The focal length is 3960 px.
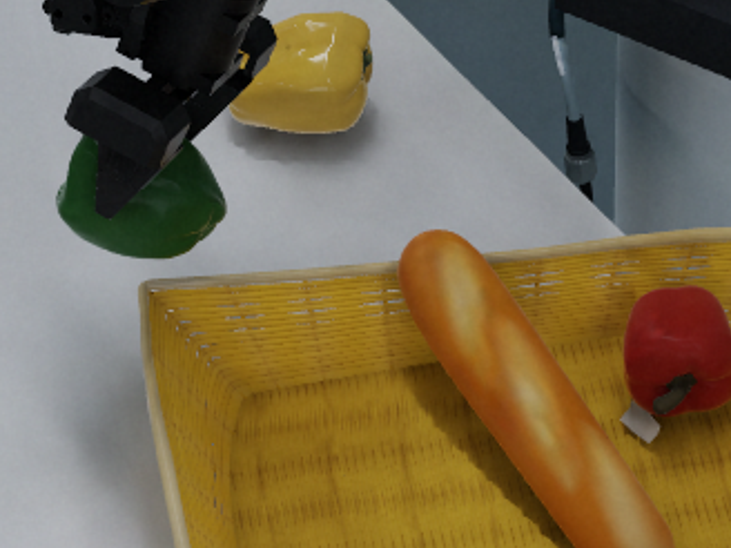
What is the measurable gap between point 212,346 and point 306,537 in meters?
0.141

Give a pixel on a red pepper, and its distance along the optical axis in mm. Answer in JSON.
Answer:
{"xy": [689, 368], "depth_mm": 2344}

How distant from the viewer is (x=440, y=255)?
2.364 meters

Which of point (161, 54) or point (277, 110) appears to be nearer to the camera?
point (161, 54)

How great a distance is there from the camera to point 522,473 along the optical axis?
2.325 meters

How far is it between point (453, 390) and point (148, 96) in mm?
300

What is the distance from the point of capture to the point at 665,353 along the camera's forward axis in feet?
7.661

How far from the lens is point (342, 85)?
2529 mm

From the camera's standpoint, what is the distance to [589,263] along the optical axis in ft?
7.924

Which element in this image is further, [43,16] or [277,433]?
[43,16]

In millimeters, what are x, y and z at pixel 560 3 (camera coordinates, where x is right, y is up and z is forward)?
(135, 187, 2741)

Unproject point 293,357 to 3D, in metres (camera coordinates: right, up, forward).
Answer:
(-0.044, -0.051, 2.409)

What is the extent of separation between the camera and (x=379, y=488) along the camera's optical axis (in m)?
2.358

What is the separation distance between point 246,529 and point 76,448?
0.131 m

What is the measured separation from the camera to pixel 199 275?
8.198 ft

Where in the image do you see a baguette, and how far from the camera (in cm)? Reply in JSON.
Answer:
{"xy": [460, 292], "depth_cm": 235.3}

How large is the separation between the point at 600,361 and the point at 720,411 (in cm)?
8.2

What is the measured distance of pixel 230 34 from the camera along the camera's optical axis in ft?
7.399
